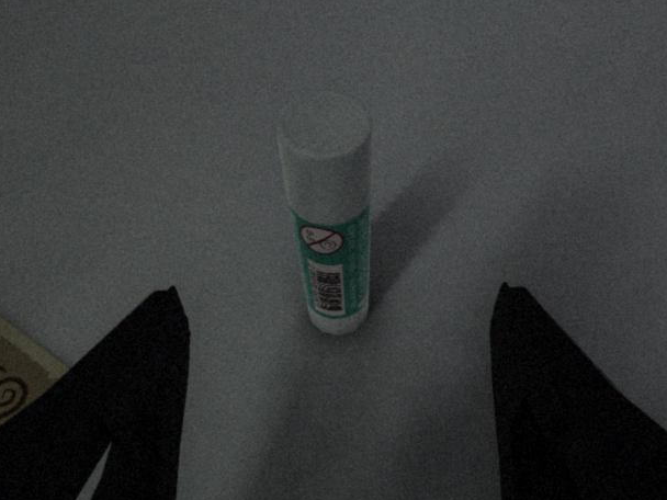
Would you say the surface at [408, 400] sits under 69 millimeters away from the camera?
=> Nope
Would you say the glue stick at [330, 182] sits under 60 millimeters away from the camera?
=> Nope
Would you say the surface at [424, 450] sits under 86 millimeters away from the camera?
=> Nope
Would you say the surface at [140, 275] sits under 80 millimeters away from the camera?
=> Nope
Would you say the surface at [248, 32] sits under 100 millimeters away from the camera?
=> Nope
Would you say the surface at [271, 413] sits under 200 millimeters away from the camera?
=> Yep
